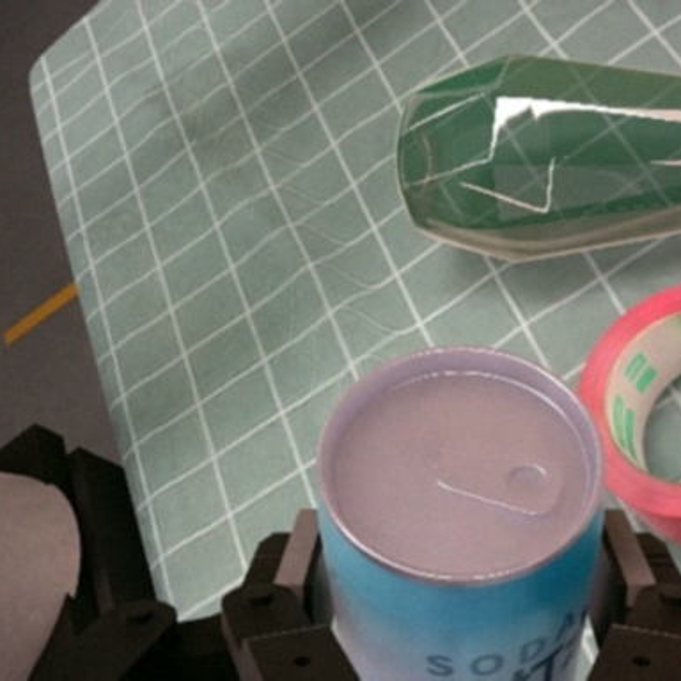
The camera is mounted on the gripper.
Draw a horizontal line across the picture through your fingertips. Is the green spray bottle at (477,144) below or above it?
above
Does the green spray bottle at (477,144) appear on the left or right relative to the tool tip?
right
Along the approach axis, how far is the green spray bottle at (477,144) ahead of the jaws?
27.8 centimeters
